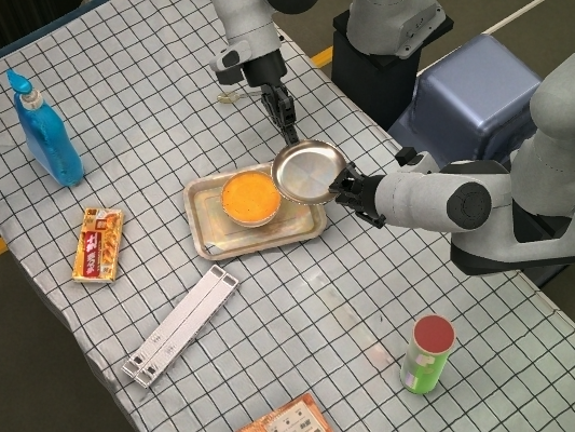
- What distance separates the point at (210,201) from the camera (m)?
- Roughly 1.66 metres.
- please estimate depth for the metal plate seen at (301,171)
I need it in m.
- It's about 1.54 metres away.
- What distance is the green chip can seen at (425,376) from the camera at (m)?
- 1.39 metres, roughly.
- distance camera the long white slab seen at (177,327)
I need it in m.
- I'd estimate 1.52 metres.
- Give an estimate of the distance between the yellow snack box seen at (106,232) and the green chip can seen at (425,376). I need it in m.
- Just about 0.66 metres.
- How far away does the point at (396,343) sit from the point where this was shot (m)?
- Estimated at 1.52 metres.
